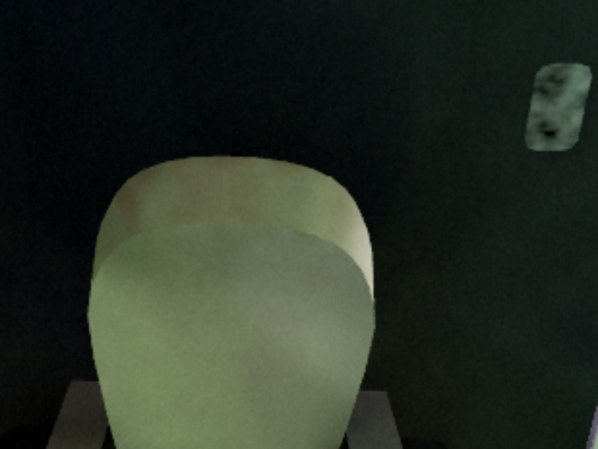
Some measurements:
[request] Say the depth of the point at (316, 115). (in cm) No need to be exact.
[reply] About 14 cm from the camera.
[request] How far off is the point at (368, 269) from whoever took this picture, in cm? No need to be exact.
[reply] About 12 cm.
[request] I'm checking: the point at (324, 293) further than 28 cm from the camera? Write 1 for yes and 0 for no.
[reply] 0
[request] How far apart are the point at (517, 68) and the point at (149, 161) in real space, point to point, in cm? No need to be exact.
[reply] Just about 4 cm.
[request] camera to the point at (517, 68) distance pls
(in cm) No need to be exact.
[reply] The camera is 14 cm from the point at (517, 68).
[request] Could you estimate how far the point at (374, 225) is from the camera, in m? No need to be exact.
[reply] It's 0.15 m away.
